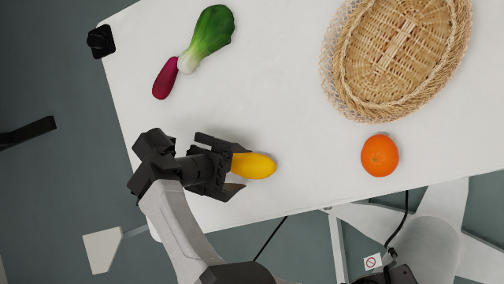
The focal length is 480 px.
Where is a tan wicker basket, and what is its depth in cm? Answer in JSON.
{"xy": [392, 58], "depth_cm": 90.9}
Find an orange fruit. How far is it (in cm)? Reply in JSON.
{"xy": [383, 156], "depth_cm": 87.5}
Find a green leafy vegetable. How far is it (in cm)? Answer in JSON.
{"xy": [220, 32], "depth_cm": 103.9}
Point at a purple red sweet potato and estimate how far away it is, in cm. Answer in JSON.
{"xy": [164, 83], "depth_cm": 112.7}
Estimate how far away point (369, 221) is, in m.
1.63
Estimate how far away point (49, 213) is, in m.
2.52
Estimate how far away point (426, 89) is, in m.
0.88
